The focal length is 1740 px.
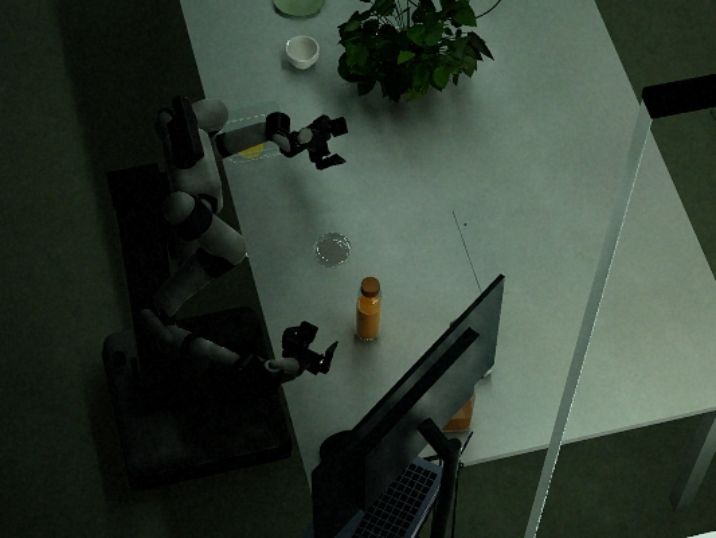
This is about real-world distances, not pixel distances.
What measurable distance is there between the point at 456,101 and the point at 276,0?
25.00 inches

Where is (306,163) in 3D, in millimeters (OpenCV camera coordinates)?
(-143, -295, 4868)

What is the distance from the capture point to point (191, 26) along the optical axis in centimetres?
512.5

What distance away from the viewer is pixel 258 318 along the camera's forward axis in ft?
17.356

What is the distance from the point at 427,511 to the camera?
3.944 metres

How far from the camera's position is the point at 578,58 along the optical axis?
16.747 feet

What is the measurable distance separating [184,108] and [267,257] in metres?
0.689

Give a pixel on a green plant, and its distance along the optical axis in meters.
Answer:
(395,47), 4.760 meters

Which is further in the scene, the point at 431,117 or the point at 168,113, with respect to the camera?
the point at 431,117

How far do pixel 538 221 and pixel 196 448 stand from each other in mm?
1182

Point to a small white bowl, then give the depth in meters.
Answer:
(302,51), 5.064 meters

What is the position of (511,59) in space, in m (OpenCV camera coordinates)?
(0.449, -0.612, 5.094)

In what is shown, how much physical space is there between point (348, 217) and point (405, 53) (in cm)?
47.5

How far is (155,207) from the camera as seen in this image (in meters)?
4.266

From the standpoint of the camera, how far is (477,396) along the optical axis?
4484 millimetres

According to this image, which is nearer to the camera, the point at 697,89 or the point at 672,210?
the point at 697,89

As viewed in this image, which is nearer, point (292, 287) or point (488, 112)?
point (292, 287)

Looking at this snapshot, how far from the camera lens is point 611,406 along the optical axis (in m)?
4.479

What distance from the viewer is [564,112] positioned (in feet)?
16.387

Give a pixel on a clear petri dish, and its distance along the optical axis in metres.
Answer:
[336,253], 4.681 metres
